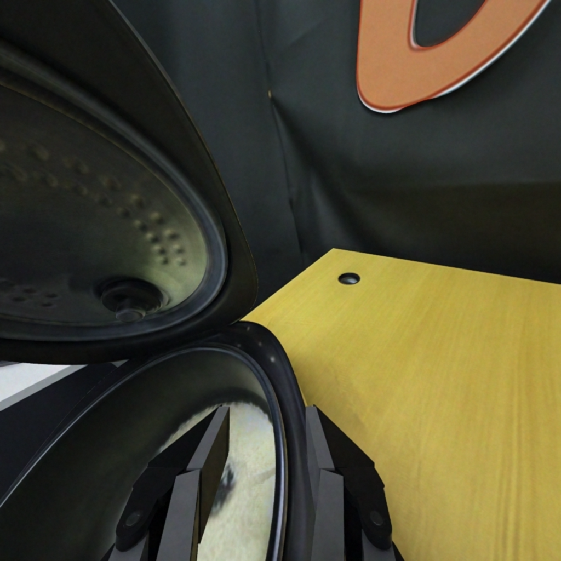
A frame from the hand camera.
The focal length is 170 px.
- which is nearer, pixel (494, 433) or pixel (146, 161)
= pixel (146, 161)
- How far does pixel (102, 354) lie from the point of view of this shot (centimeters)? Digits only.
= 18.8
- What's the distance from my viewpoint to pixel (518, 414) (centimeters)? Digits only.
= 20.9
- Tell me which of pixel (196, 208) and pixel (252, 347) sits nearer to the lens.
= pixel (196, 208)
- depth of pixel (185, 471)
[centimeters] Digits only.
= 6.7
